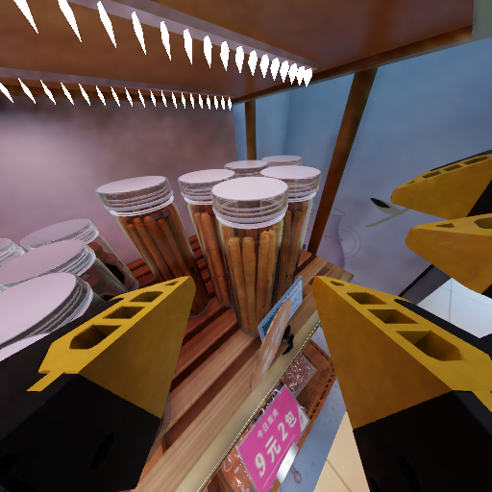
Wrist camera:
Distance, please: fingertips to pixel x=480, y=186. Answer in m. 0.211
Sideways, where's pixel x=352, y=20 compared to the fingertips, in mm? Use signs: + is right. +71
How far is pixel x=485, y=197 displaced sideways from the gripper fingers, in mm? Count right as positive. +201
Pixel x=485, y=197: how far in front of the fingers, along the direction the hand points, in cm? 6.6
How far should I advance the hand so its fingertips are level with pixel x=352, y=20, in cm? 11.5
